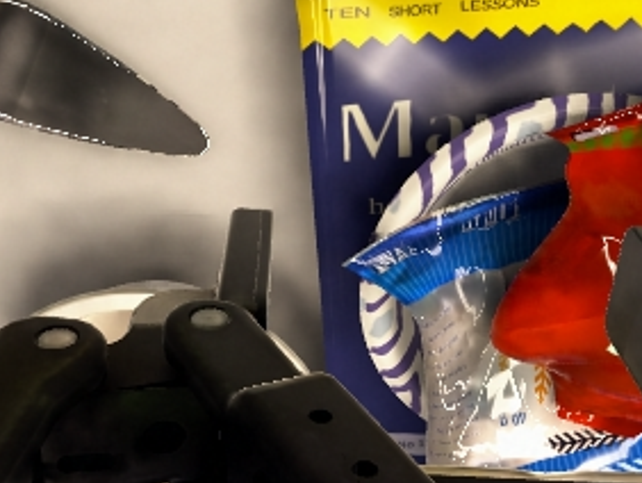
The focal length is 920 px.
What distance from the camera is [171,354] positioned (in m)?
0.114

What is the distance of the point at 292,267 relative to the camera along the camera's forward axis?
431mm

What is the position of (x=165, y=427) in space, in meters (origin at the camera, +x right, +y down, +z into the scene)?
(-0.019, 0.023, 0.114)

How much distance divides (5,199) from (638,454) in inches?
11.19

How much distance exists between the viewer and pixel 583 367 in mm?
315

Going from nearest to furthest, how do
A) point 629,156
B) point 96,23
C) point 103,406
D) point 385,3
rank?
point 103,406, point 629,156, point 385,3, point 96,23

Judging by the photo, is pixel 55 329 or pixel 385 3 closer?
pixel 55 329

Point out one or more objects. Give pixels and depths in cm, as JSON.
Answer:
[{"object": "metal cake server", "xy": [46, 55], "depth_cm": 37.2}]

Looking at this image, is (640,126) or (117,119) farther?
(117,119)

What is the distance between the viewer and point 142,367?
0.376 feet

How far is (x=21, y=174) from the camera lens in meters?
0.404

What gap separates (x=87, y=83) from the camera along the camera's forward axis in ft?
1.244

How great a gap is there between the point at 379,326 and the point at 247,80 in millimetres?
119

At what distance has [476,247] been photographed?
0.336 m

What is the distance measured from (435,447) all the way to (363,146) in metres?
0.117

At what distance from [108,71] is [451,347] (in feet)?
0.582

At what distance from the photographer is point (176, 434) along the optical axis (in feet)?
0.376

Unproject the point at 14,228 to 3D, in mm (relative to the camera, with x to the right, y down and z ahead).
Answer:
(-138, -5, 416)
